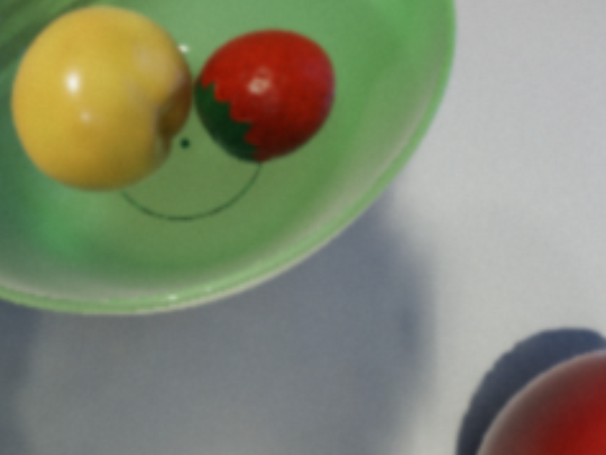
In this image, the depth of the small red fruit at column 269, row 83 is roughly 5.3 inches.
Of the spot at pixel column 407, row 328 and the spot at pixel column 93, row 157, the more distant from the viewpoint is the spot at pixel column 407, row 328.
In camera coordinates, the spot at pixel column 116, row 164 has a depth of 5.2 inches.
Measured in 3D, the distance from the yellow fruit at column 121, row 121 to the spot at pixel column 407, row 328 is 4.3 inches.
In camera coordinates, the yellow fruit at column 121, row 121 has a depth of 4.9 inches.
